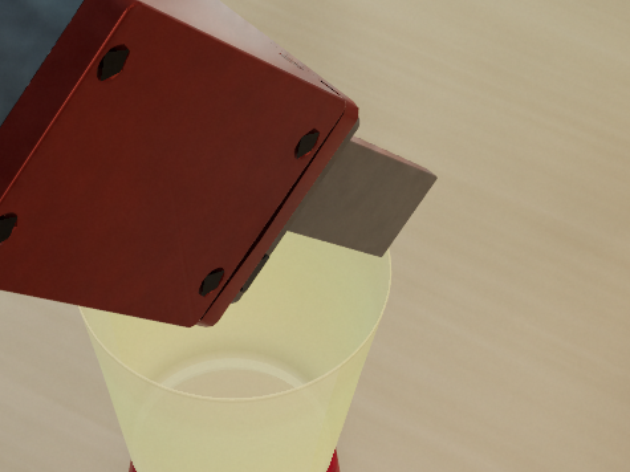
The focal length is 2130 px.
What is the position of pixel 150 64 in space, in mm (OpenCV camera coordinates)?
(-21, -22, 274)

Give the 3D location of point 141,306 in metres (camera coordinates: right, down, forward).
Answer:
(-0.025, 0.010, 0.311)

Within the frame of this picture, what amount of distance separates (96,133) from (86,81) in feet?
0.035

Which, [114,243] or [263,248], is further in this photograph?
[263,248]

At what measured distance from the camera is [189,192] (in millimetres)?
302

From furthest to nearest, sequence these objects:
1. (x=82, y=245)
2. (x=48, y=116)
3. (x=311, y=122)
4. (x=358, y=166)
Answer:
(x=358, y=166)
(x=311, y=122)
(x=82, y=245)
(x=48, y=116)

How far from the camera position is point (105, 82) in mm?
268

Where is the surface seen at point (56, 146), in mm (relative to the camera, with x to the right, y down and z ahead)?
(-32, -11, 268)

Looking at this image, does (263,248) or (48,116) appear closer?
(48,116)

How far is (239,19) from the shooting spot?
1.092ft

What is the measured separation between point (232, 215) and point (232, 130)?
1.9cm

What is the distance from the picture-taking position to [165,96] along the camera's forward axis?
0.281 metres

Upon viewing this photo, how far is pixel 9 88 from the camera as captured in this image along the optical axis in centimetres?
26.8

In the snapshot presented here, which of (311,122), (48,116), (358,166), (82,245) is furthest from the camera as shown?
(358,166)

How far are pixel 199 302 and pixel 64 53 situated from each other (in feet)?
0.227

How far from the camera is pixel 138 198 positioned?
0.957 ft

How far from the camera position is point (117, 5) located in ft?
0.863

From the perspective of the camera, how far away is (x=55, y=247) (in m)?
0.283

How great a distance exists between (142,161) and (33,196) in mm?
20

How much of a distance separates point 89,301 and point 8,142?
0.038 metres

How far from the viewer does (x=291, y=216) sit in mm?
345
